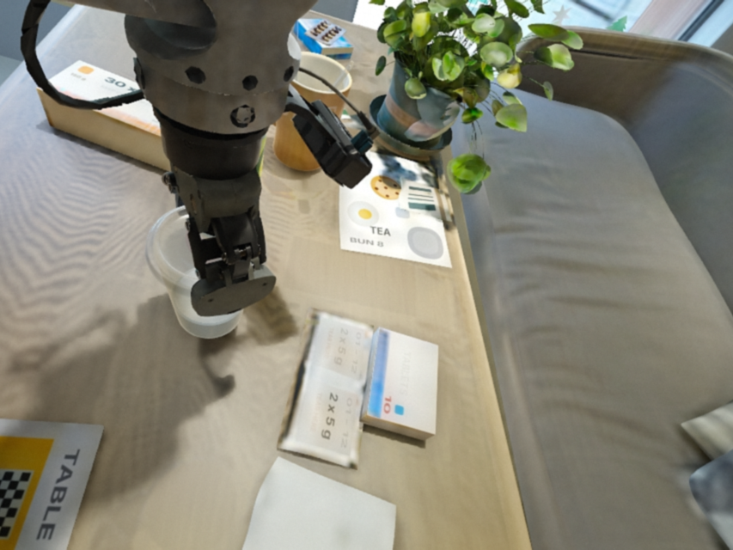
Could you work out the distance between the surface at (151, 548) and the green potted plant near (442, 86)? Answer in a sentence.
Taking depth into account, the surface at (151, 548) and the green potted plant near (442, 86) are 634 mm apart.
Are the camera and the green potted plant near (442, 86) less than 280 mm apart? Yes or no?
No.
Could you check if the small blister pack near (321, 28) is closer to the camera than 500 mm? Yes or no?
No.
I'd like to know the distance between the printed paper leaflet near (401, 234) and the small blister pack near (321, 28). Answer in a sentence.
Going straight from the printed paper leaflet near (401, 234) to the small blister pack near (321, 28) covers 500 mm.
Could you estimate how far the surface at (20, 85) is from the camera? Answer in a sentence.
The surface at (20, 85) has a depth from the camera of 505 mm.
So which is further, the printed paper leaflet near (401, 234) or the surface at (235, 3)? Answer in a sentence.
Of the printed paper leaflet near (401, 234) and the surface at (235, 3), the camera is farther from the printed paper leaflet near (401, 234).
